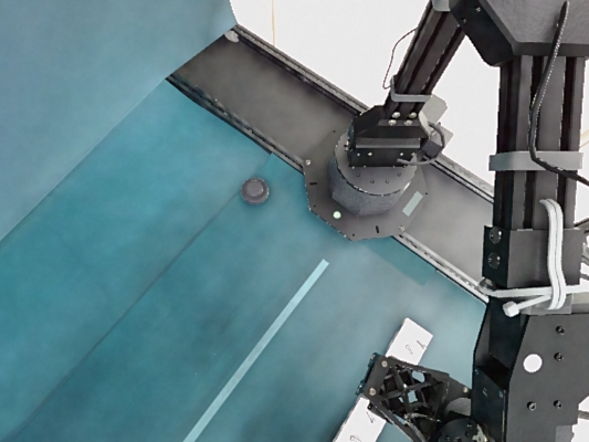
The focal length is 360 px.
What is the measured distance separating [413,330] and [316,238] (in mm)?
207

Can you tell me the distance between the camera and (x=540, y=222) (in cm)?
20.6

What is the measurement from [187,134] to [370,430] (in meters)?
0.559

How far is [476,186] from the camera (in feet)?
2.053

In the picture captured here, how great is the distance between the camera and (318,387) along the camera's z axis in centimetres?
52.7

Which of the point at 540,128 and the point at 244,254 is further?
the point at 244,254

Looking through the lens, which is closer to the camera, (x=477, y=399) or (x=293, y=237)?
(x=477, y=399)

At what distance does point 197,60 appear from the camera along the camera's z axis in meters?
0.721

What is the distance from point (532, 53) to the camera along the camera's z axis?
0.635 ft

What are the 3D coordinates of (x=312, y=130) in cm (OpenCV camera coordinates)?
(3.3, -16.7, 67.6)

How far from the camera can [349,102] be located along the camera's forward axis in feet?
2.217

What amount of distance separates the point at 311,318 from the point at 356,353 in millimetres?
84

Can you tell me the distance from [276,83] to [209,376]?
1.737ft

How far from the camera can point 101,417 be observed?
19.98 inches

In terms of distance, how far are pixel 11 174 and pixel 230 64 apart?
41.1cm

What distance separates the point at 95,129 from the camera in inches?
24.36

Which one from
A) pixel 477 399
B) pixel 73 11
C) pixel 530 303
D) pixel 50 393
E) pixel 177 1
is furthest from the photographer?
pixel 177 1

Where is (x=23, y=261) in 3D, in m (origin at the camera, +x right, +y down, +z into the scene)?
(-0.415, 0.062, 0.576)

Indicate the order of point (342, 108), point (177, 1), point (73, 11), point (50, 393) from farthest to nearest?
point (342, 108), point (177, 1), point (50, 393), point (73, 11)

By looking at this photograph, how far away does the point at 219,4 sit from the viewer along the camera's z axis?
0.677 m

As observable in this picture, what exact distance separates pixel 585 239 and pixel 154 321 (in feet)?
2.300

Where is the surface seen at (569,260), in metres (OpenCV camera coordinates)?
(0.160, 0.023, 0.206)

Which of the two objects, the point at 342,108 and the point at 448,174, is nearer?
the point at 448,174
